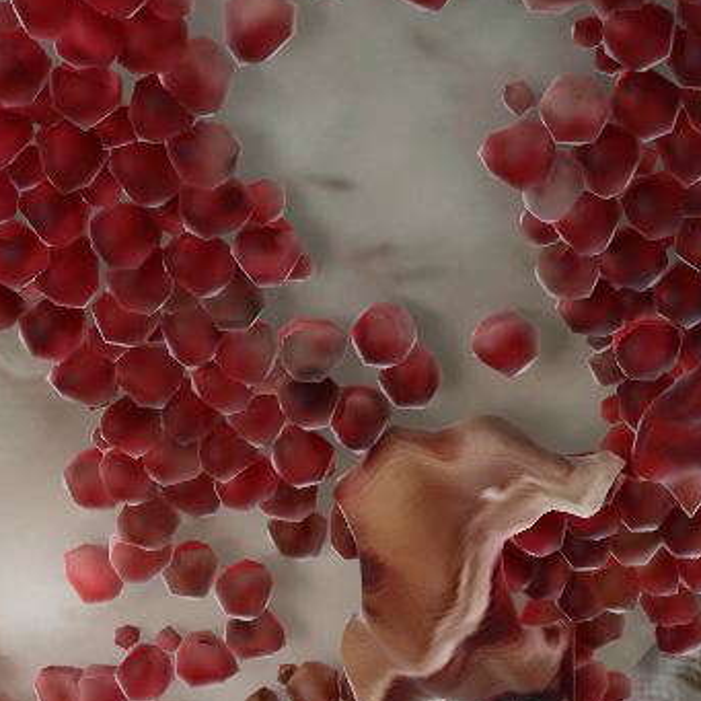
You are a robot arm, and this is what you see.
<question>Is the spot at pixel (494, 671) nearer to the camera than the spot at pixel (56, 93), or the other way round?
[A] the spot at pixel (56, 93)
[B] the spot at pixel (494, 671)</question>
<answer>A</answer>
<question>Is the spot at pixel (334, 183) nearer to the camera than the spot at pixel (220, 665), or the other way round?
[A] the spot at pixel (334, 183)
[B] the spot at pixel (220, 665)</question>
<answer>A</answer>
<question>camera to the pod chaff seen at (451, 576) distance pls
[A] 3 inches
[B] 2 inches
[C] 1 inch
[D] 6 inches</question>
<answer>D</answer>
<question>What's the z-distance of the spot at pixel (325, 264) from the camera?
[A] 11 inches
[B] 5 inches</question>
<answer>B</answer>
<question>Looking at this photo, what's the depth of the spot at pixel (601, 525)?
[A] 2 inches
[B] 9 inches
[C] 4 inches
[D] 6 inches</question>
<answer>D</answer>
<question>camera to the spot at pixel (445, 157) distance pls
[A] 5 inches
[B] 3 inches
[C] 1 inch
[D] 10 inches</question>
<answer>A</answer>
